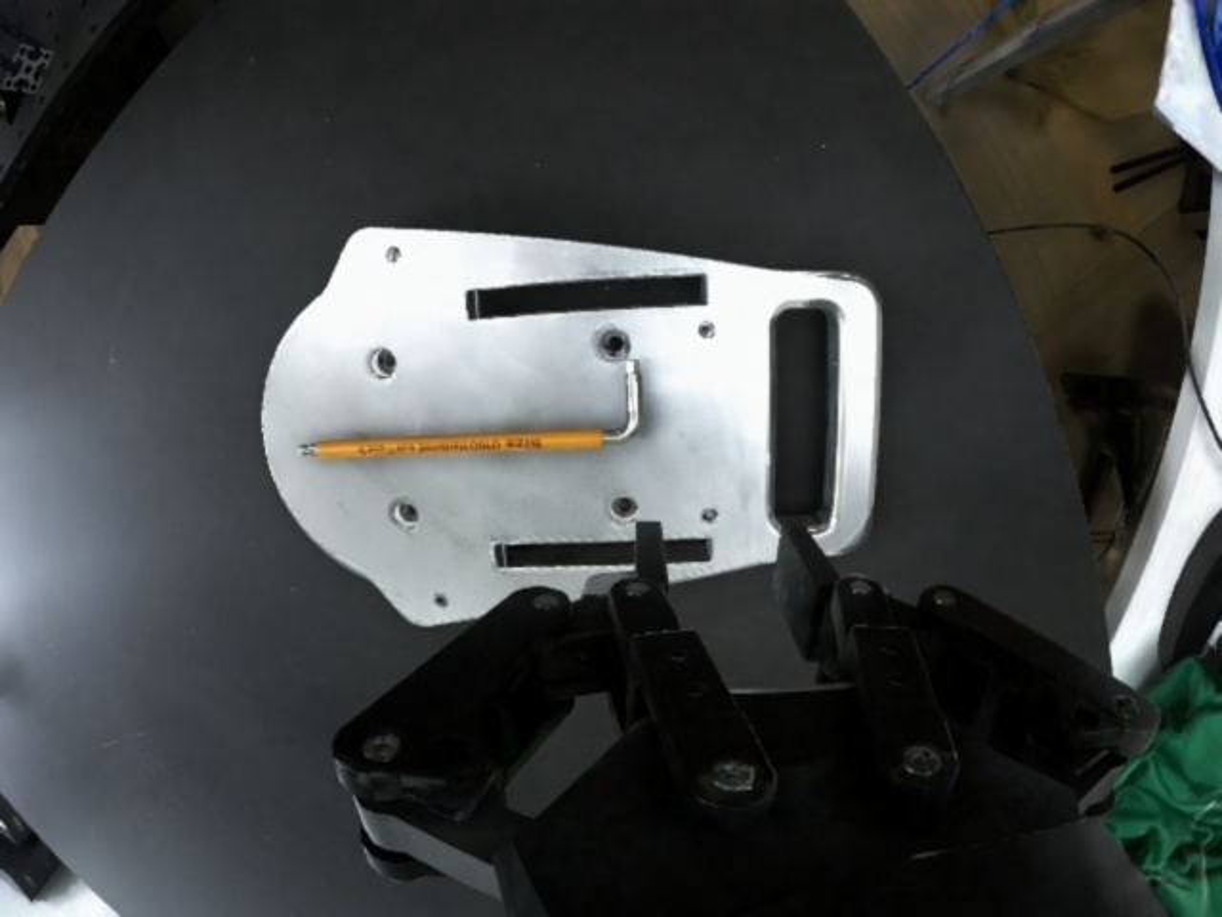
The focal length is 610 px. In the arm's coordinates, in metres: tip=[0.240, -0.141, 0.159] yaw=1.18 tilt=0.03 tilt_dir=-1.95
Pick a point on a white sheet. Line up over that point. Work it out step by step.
White sheet: at (1173, 104)
Spot straight below the gripper: (695, 464)
Gap right in the picture ≈ 0.321 m
Gap up in the picture ≈ 0.234 m
Picture right, in the arm's axes = (cos(yaw), sin(yaw)) = (cos(1.18), sin(1.18)) = (0.381, 0.925)
Picture up, in the arm's axes = (-sin(yaw), cos(yaw)) = (-0.925, 0.381)
Move = gap right × picture right + gap up × picture up = 0.321 × (0.381, 0.925) + 0.234 × (-0.925, 0.381) = (-0.094, 0.386) m
Target = tip + move = (0.240, -0.141) + (-0.094, 0.386) = (0.146, 0.245) m
Distance to move = √((-0.094)² + 0.386²) = 0.397 m
Lined up already (within 0.02 m)? 0.397 ≥ 0.02, so no
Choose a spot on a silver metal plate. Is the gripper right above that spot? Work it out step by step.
Silver metal plate: at (377, 308)
Spot straight below the gripper: (695, 464)
Gap right in the picture ≈ -0.136 m
Gap up in the picture ≈ 0.065 m
Picture right, in the arm's axes = (cos(yaw), sin(yaw)) = (cos(1.18), sin(1.18)) = (0.381, 0.925)
Picture up, in the arm's axes = (-sin(yaw), cos(yaw)) = (-0.925, 0.381)
Move = gap right × picture right + gap up × picture up = -0.136 × (0.381, 0.925) + 0.065 × (-0.925, 0.381) = (-0.112, -0.101) m
Target = tip + move = (0.240, -0.141) + (-0.112, -0.101) = (0.128, -0.242) m
Distance to move = √((-0.112)² + (-0.101)²) = 0.151 m
Lined up (within 0.02 m)? 0.151 ≥ 0.02, so no
